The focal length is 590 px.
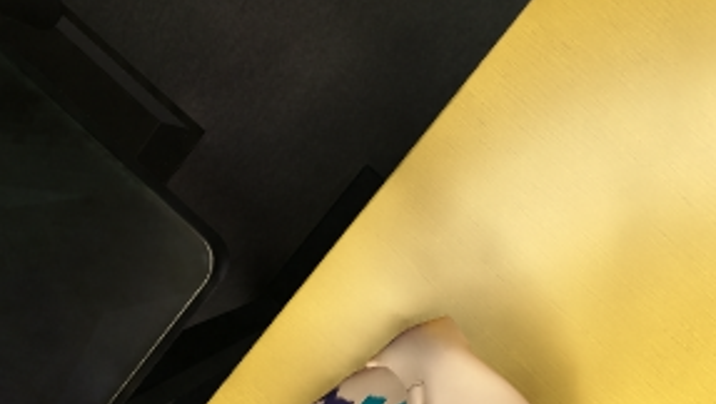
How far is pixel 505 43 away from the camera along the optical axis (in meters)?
0.24

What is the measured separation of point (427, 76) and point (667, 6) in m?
0.77

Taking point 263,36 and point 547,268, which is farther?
point 263,36

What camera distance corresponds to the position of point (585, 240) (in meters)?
0.23

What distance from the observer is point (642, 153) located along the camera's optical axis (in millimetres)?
227

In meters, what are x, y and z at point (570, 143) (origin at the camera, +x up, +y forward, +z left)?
(0.022, 0.234, -0.085)

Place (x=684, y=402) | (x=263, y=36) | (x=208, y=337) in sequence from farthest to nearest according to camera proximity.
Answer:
(x=263, y=36) > (x=208, y=337) > (x=684, y=402)

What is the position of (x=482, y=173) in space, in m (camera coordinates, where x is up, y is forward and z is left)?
(0.011, 0.242, -0.052)

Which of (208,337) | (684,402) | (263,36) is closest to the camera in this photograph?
(684,402)

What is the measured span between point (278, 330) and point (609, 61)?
17.7 centimetres

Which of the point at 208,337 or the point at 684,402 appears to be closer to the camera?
the point at 684,402

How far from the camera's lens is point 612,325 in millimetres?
227

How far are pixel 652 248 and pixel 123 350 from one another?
0.783 feet

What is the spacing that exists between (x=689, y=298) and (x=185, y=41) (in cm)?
102.2

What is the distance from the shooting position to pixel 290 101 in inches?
41.26

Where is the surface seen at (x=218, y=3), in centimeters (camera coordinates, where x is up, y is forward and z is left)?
(32.9, 108.4, 23.1)

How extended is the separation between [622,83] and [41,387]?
298mm

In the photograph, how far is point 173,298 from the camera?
0.28 metres

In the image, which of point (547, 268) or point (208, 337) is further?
point (208, 337)

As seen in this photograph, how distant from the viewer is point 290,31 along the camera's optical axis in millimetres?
1050

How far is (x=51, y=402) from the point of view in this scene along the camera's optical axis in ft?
0.95

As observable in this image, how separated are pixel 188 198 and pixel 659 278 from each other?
965 millimetres

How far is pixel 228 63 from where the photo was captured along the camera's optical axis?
107.8 cm
